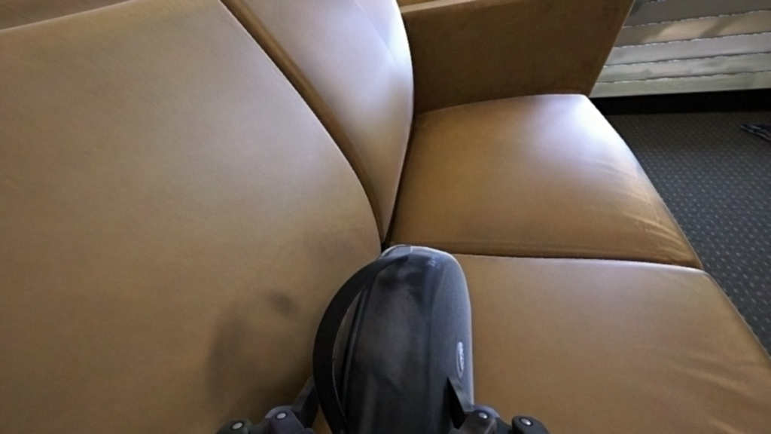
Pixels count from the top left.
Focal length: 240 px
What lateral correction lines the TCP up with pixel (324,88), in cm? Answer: 7.7 cm to the left to line up with pixel (324,88).
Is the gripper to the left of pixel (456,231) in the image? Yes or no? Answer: yes
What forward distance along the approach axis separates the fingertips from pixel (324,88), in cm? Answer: Pixel (324,88) is 8.4 cm ahead.
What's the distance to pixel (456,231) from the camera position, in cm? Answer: Its depth is about 48.5 cm.
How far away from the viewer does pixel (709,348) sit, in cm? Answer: 28.3 cm from the camera.
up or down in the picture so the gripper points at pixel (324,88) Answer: Up, in the image.
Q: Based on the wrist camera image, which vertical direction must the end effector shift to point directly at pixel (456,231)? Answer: The answer is up.
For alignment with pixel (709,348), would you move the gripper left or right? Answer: Confirmed: right.
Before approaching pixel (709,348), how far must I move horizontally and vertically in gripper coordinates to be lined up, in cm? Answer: To center pixel (709,348) on the tool axis, the gripper moves 39.1 cm to the right and 2.0 cm down.
